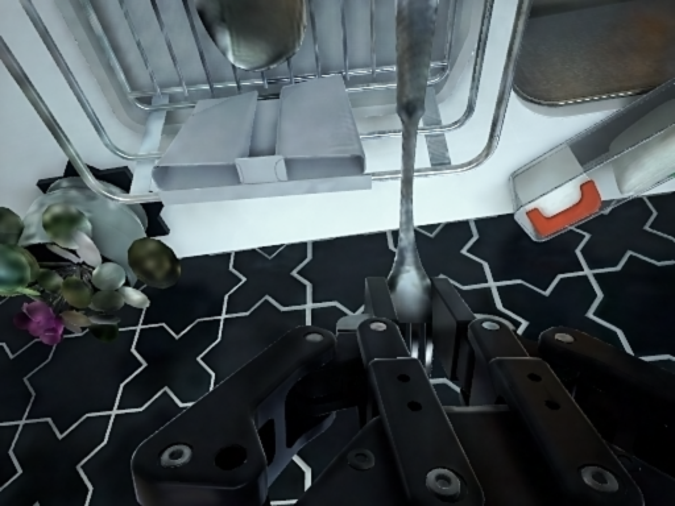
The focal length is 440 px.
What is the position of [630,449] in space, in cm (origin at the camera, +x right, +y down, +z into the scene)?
(7.1, 4.8, 10.6)

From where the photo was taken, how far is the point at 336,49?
0.39 m

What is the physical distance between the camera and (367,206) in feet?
1.78

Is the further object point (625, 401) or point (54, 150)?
point (54, 150)

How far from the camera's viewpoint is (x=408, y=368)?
97 millimetres

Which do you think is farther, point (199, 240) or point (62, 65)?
point (199, 240)

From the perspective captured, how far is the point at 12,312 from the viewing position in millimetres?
588

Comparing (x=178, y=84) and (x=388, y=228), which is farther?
(x=388, y=228)

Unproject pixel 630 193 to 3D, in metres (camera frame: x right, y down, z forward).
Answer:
(0.273, -0.056, 0.406)

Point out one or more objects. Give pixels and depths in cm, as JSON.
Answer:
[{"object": "metal dish rack", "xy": [7, 58], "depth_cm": 26.1}, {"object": "small plant", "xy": [99, 260], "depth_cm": 41.3}, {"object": "utensil caddy", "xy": [252, 152], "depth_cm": 35.5}, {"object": "steel fork", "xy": [421, 40], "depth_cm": 16.7}]

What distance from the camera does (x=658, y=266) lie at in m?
0.48

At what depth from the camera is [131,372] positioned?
50.0 cm

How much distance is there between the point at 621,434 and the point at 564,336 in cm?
2.6

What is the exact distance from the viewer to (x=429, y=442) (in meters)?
0.08

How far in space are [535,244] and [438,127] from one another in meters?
0.24

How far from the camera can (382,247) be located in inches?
22.02

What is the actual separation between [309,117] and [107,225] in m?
0.24

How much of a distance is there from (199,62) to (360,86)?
0.15m
